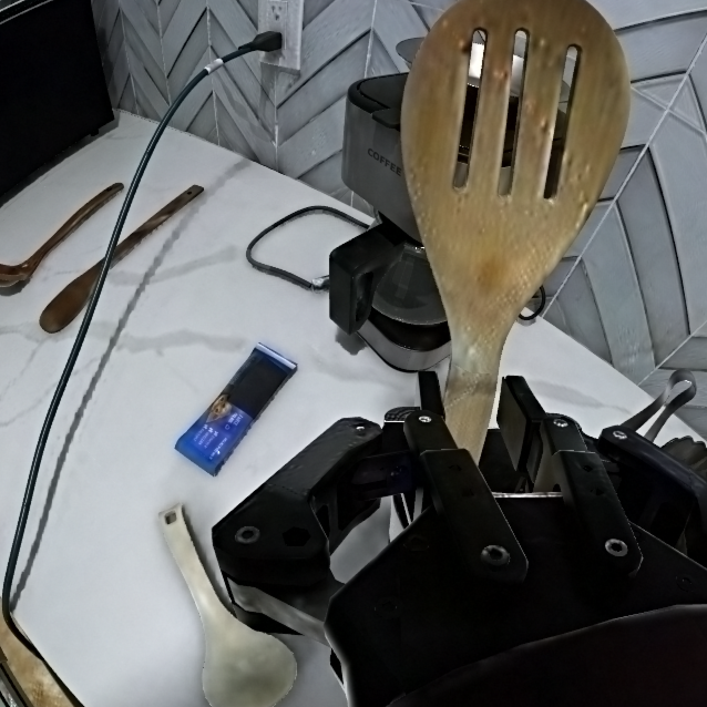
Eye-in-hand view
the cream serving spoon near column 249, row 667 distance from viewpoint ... 27.4 cm
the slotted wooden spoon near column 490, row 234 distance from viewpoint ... 12.4 cm
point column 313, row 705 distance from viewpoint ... 26.0 cm
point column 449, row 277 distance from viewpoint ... 13.2 cm
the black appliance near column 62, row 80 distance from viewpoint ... 56.8 cm
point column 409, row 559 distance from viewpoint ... 7.4 cm
